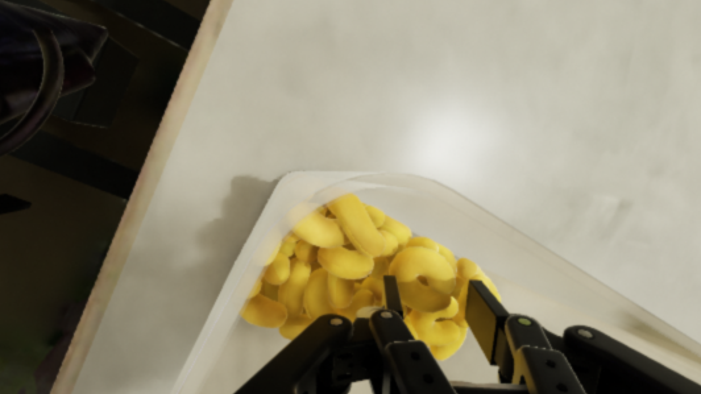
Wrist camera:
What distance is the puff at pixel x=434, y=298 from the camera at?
Approximately 16.4cm
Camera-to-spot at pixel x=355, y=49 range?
Approximately 19.6cm
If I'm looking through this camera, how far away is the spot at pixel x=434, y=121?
Approximately 21.2cm
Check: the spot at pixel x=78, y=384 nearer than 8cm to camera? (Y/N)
N
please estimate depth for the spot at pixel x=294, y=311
Approximately 17.1cm
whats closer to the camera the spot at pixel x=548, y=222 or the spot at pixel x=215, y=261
The spot at pixel x=215, y=261
